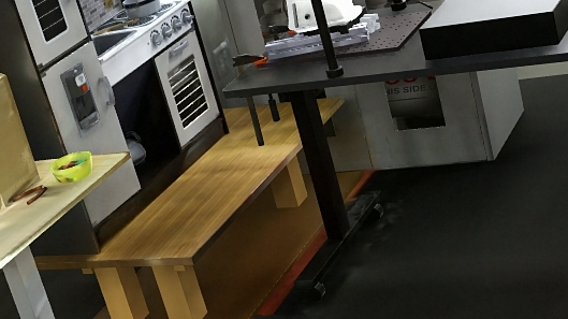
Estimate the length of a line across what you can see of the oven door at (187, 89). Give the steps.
Physical span ≈ 31.8 cm
Edge pixels: (174, 44), (200, 130)
Span in pixels = sqrt((200 - 174)^2 + (130 - 44)^2) = 90 px
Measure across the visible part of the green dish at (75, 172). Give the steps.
Physical span ≈ 11.2 cm
Edge pixels: (52, 172), (92, 162)
Span in pixels = sqrt((92 - 52)^2 + (172 - 162)^2) = 41 px
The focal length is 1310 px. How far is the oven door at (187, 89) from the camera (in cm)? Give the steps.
Depth = focal length * physical span / span in pixels = 1310 * 31.8 / 90 = 462.9 cm
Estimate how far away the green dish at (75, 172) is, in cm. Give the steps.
Depth = focal length * physical span / span in pixels = 1310 * 11.2 / 41 = 357.9 cm
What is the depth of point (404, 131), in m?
4.76
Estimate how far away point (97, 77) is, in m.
4.03
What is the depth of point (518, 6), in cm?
342.2
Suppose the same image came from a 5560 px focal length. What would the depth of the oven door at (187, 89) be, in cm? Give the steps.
Depth = focal length * physical span / span in pixels = 5560 * 31.8 / 90 = 1964.5 cm
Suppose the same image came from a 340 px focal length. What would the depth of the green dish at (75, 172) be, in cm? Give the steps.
Depth = focal length * physical span / span in pixels = 340 * 11.2 / 41 = 92.9 cm
